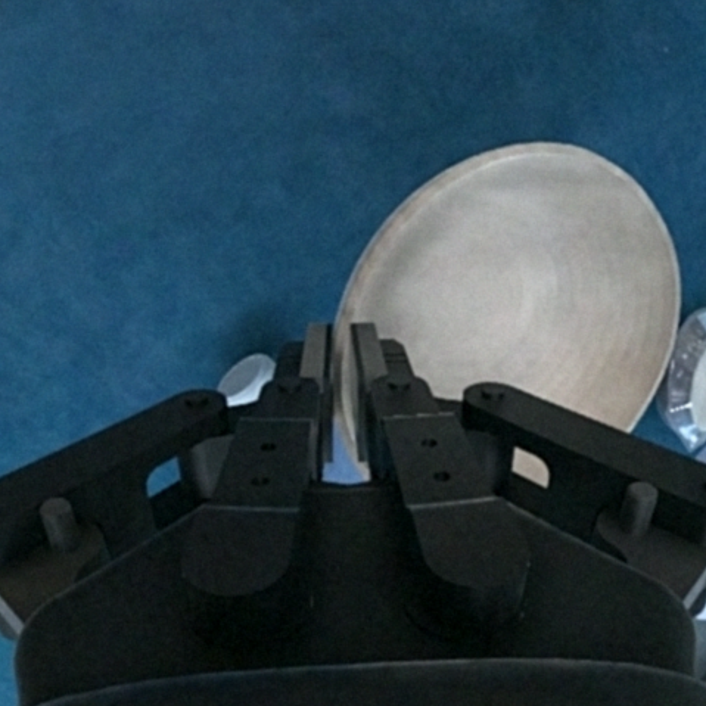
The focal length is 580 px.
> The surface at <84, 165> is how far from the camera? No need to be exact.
Around 22 centimeters
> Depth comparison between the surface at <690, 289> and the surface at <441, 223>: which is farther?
The surface at <690, 289>
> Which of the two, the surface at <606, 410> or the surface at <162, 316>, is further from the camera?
The surface at <162, 316>
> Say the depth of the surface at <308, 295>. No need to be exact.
Around 28 centimeters
